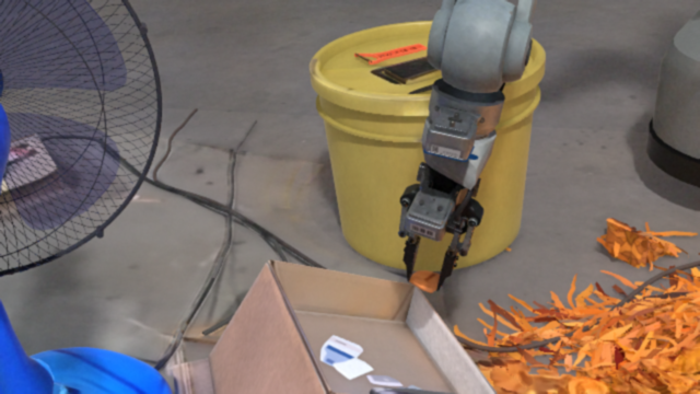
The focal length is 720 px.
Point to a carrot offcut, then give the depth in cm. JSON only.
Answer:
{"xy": [428, 277], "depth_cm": 88.8}

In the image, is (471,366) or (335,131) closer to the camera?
(471,366)

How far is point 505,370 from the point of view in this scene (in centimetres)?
91.4

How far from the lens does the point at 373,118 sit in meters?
0.99

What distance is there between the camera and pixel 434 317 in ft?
3.06

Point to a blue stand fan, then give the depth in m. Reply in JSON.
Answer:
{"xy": [66, 173], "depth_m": 0.781}

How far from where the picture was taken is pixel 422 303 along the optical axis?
3.165 ft

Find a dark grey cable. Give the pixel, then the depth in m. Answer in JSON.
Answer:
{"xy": [657, 276], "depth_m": 1.048}

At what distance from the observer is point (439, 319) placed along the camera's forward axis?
3.019 ft

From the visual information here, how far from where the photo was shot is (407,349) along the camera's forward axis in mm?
940

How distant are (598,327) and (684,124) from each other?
1.281 ft

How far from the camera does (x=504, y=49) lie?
676 millimetres

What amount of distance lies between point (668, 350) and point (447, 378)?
26.2 cm

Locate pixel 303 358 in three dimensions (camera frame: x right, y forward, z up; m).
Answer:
(-0.048, 0.749, -0.167)

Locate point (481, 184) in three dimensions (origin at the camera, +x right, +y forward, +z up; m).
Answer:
(0.189, 1.038, 0.018)

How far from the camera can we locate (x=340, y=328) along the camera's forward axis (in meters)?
0.94

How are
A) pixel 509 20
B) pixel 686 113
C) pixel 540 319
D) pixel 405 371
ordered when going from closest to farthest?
pixel 509 20 → pixel 405 371 → pixel 540 319 → pixel 686 113

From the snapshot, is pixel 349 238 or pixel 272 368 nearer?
pixel 272 368

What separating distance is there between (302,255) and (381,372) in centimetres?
34.1

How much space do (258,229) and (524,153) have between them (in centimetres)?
46.5
